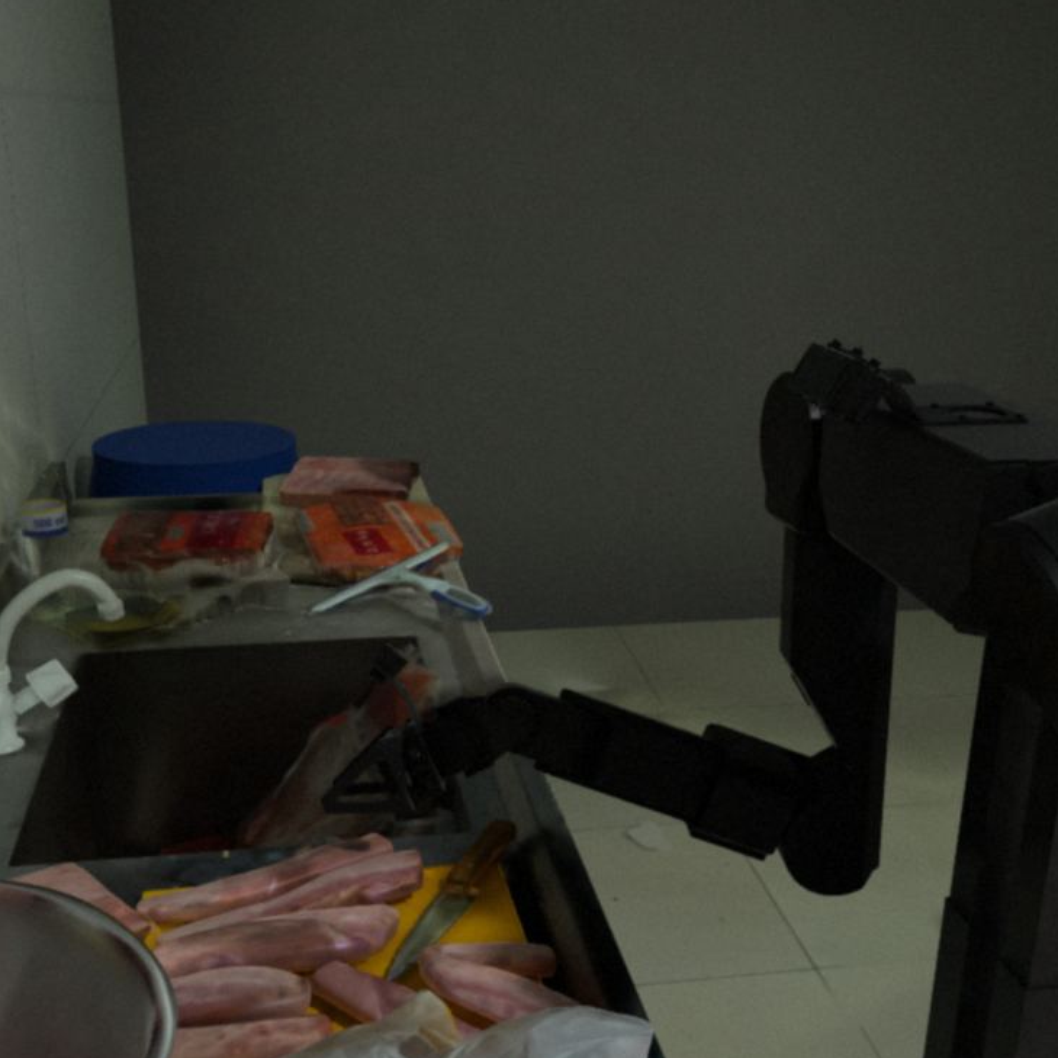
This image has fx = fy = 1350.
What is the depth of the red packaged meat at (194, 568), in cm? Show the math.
Physical size ≈ 24.8 cm
Endpoints: (99, 568), (276, 568)
Size in the image = 276 - 99 = 177 px
Distance from the camera = focal length · physical size / size in the image = 1350 · 24.8 / 177 = 189.2 cm
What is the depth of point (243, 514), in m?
2.099
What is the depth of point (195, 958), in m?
1.036
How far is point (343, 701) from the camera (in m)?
1.815
